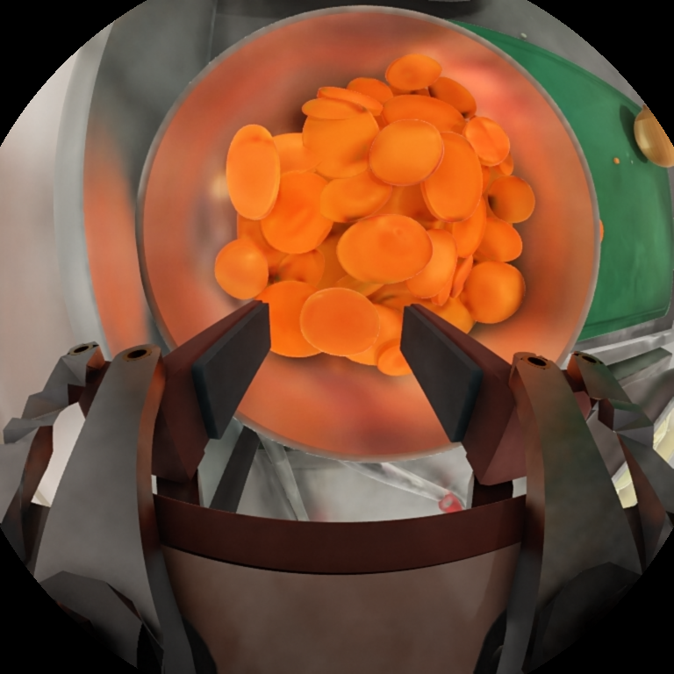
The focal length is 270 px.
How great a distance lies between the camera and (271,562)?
1.5 cm

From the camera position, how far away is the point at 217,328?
0.068m

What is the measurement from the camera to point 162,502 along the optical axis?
18 millimetres

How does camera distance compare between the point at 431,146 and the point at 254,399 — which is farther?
the point at 254,399

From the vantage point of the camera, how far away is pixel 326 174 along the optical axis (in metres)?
0.117

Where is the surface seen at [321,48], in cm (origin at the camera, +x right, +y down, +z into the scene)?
(-0.8, -14.6, 7.8)

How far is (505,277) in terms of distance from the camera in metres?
0.139

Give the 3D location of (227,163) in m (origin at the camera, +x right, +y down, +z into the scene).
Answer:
(-0.051, -0.082, 0.100)

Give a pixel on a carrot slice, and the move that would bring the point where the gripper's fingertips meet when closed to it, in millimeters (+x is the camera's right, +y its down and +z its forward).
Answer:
[323, 319], offset (-6, -3, 15)

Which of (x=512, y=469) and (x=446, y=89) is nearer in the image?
(x=512, y=469)

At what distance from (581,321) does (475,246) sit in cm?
7.5

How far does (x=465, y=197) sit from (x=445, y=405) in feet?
0.331

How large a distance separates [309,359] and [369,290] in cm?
6.1

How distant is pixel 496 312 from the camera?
0.148 metres

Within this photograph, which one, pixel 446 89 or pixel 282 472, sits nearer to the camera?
pixel 446 89

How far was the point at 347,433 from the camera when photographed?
0.134 meters

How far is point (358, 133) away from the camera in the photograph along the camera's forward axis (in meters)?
0.104

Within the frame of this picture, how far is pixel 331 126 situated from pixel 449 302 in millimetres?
119
